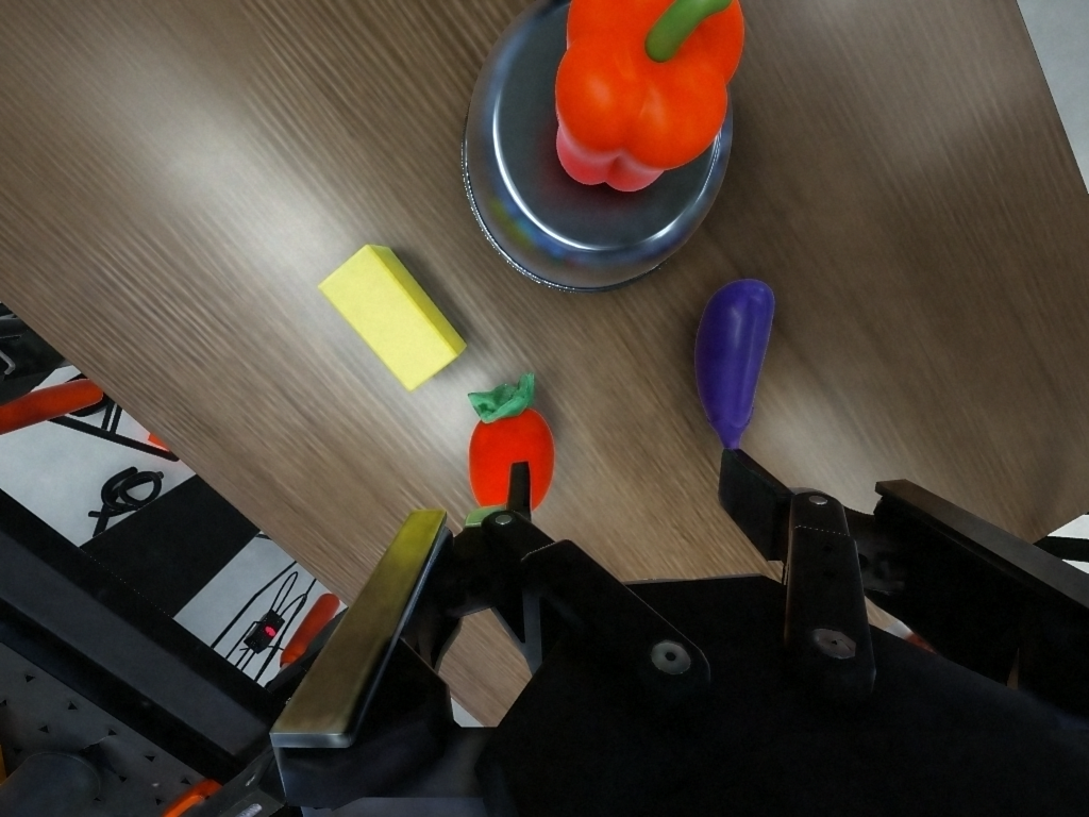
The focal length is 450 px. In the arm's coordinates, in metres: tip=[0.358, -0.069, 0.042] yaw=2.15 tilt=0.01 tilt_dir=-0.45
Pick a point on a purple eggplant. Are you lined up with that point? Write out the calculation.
Purple eggplant: at (720, 366)
Spot straight below the gripper: (594, 409)
Gap right in the image ≈ 0.055 m
Gap up in the image ≈ 0.026 m
Image right, in the arm's axes = (cos(yaw), sin(yaw)) = (cos(2.15), sin(2.15)) = (-0.547, 0.837)
Image up, in the arm's axes = (-sin(yaw), cos(yaw)) = (-0.837, -0.547)
Move = gap right × image right + gap up × image up = 0.055 × (-0.547, 0.837) + 0.026 × (-0.837, -0.547) = (-0.052, 0.032) m
Goal = tip + move = (0.358, -0.069) + (-0.052, 0.032) = (0.306, -0.037) m
Distance to move = √((-0.052)² + 0.032²) = 0.061 m
Lined up (within 0.02 m)? 0.061 ≥ 0.02, so no
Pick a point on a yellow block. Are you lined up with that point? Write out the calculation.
Yellow block: at (368, 299)
Spot straight below the gripper: (594, 409)
Gap right in the image ≈ -0.102 m
Gap up in the image ≈ 0.064 m
Image right, in the arm's axes = (cos(yaw), sin(yaw)) = (cos(2.15), sin(2.15)) = (-0.547, 0.837)
Image up, in the arm's axes = (-sin(yaw), cos(yaw)) = (-0.837, -0.547)
Move = gap right × image right + gap up × image up = -0.102 × (-0.547, 0.837) + 0.064 × (-0.837, -0.547) = (0.002, -0.120) m
Goal = tip + move = (0.358, -0.069) + (0.002, -0.120) = (0.360, -0.189) m
Distance to move = √(0.002² + (-0.120)²) = 0.120 m
Lined up (within 0.02 m)? 0.120 ≥ 0.02, so no
